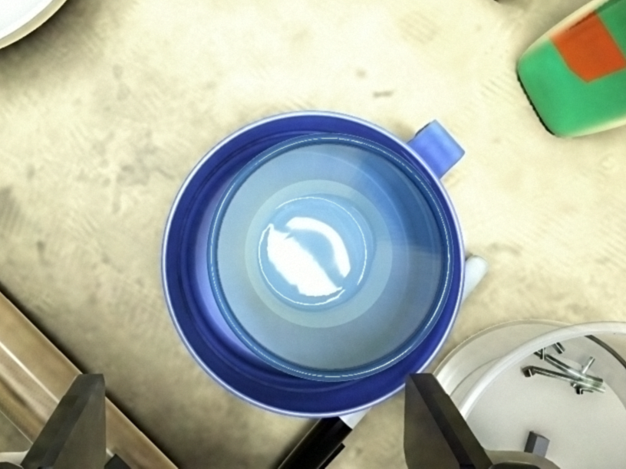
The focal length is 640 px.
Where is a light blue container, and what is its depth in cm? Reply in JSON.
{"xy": [299, 221], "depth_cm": 26.4}
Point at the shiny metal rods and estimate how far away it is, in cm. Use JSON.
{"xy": [589, 380], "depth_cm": 25.8}
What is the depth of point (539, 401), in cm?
26.0
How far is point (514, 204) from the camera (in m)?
0.27
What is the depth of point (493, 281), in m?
0.27
